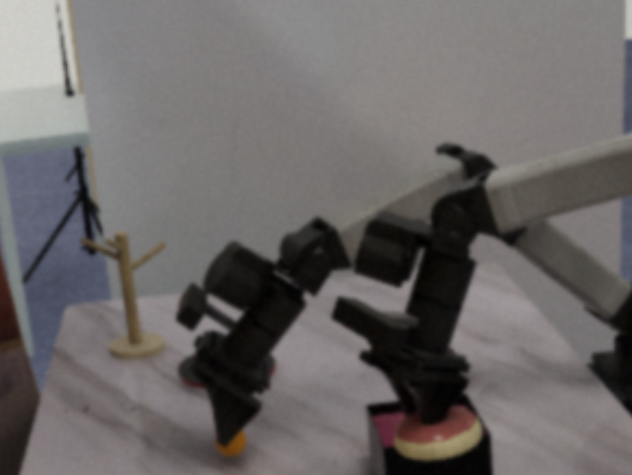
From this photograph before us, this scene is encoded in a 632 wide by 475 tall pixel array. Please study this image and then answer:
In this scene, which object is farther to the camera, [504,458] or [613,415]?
[613,415]

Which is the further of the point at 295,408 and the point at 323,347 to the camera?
the point at 323,347

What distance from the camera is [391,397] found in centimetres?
165.1

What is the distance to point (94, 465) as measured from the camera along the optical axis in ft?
4.947

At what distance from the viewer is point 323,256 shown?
1413 mm

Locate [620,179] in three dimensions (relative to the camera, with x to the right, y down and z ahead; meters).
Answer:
(0.294, -0.055, 1.157)

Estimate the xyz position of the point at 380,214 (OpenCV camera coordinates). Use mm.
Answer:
(68, -24, 1264)

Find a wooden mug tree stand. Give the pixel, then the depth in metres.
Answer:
(134, 349), 1.869 metres

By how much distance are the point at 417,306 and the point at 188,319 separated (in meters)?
0.305

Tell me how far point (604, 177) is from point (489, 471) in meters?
0.390

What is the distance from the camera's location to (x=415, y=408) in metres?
1.321

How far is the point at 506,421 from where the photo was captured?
1.551 meters

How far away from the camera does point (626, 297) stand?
5.194 feet

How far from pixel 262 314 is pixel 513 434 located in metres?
0.367

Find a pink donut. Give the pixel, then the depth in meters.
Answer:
(441,441), 1.255 meters

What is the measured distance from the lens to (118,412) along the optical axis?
1.664 m

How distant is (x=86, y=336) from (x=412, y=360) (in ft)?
2.963

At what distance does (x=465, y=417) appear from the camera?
1.293 m

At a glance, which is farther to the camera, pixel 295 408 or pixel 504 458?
pixel 295 408
